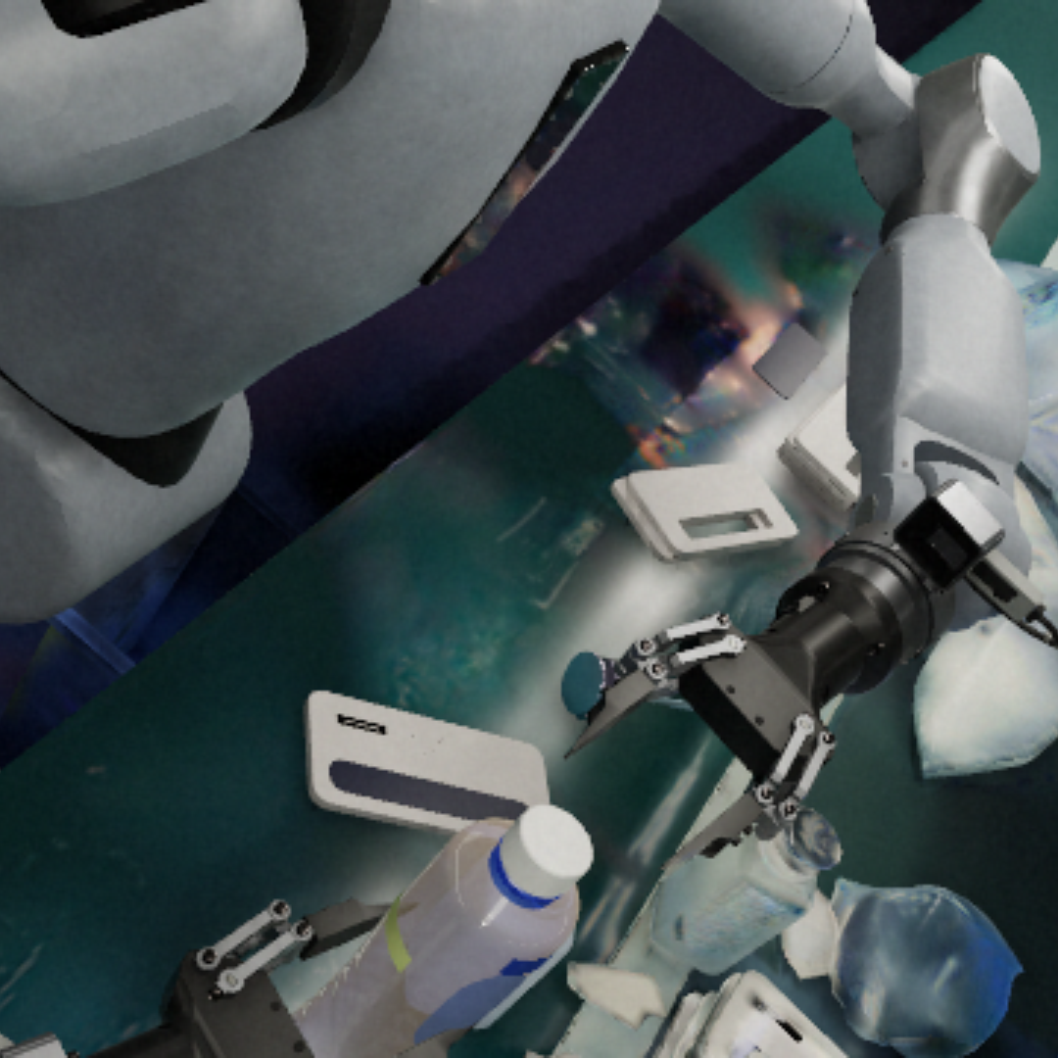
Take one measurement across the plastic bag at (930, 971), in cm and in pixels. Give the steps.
True size ≈ 12.3 cm
Edge pixels: (831, 965), (1013, 977)
Apparent size = √((1013 - 831)² + (977 - 965)²) = 182 px
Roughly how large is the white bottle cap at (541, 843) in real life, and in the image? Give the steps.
True size ≈ 3.6 cm
Edge pixels: (517, 819), (578, 881)
Apparent size = √((578 - 517)² + (881 - 819)²) = 87 px
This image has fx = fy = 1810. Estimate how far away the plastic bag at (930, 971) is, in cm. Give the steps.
Depth = focal length × true size / apparent size = 1810 × 12.3 / 182 = 122.3 cm
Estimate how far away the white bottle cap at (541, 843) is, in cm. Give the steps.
Depth = focal length × true size / apparent size = 1810 × 3.6 / 87 = 74.9 cm
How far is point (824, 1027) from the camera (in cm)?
115.0
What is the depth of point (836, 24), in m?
1.101
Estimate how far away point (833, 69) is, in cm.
111.7
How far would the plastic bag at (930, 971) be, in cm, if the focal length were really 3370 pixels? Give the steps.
Depth = focal length × true size / apparent size = 3370 × 12.3 / 182 = 227.8 cm
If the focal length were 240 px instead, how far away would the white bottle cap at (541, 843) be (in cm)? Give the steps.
Depth = focal length × true size / apparent size = 240 × 3.6 / 87 = 9.9 cm
